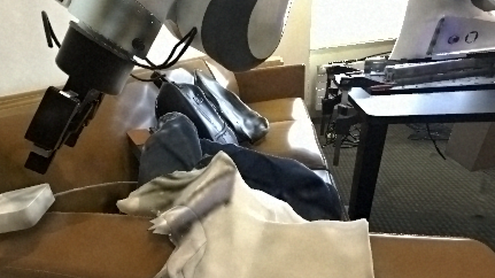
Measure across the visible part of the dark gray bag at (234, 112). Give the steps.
Actual span ≈ 39.8 cm
Edge pixels: (194, 81), (263, 136)
Apparent span = √((263 - 194)² + (136 - 81)²) = 88 px
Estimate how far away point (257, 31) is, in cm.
23.5
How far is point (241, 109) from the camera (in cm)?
123.1
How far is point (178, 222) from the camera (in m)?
0.257
